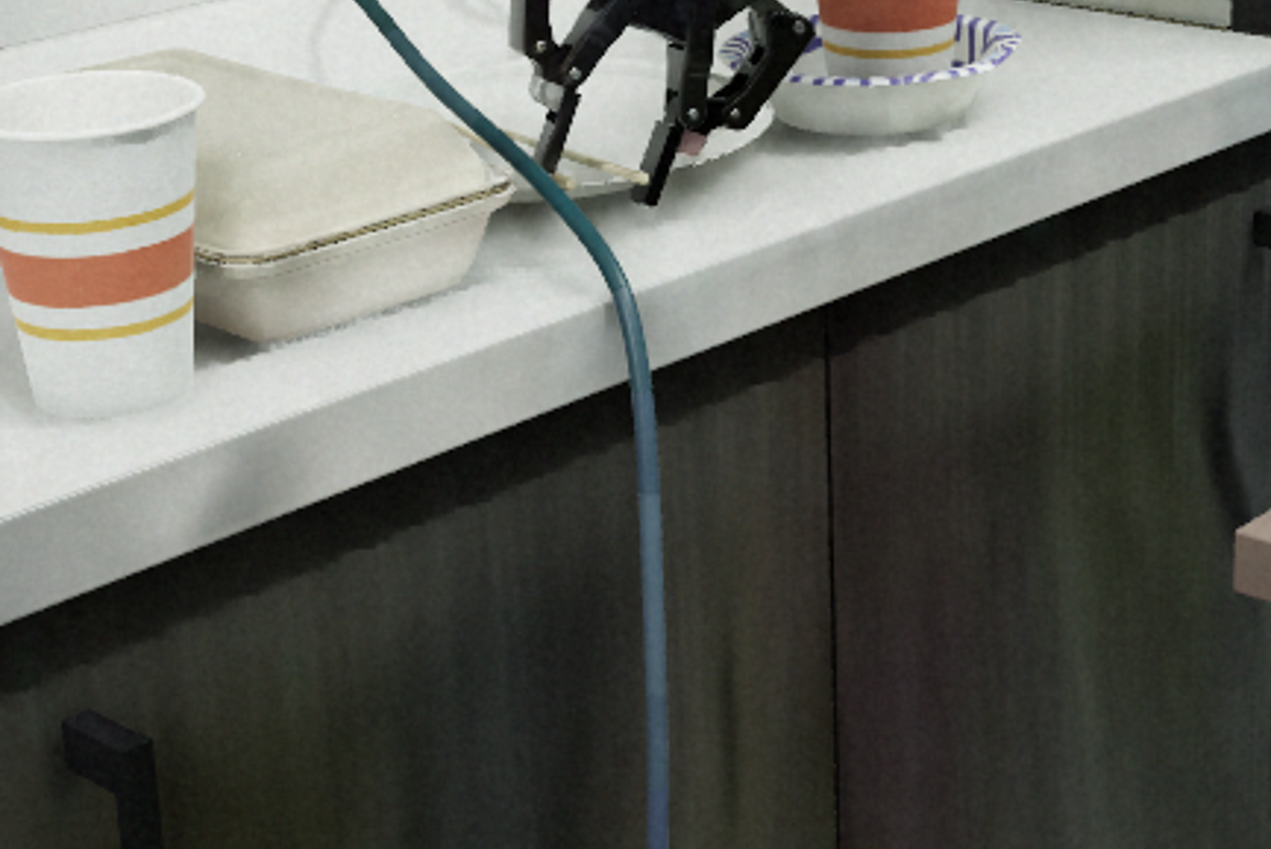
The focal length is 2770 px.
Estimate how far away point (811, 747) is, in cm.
132.5
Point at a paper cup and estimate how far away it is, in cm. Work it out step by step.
Position in the image: (66, 286)
Edge pixels: (102, 71), (102, 417)
Size in pixels = 417 - 71 = 346 px
Real size ≈ 13.4 cm
Distance from the camera = focal length × real size / size in pixels = 2770 × 13.4 / 346 = 107.3 cm
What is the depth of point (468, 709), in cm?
114.7
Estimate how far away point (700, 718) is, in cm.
125.9
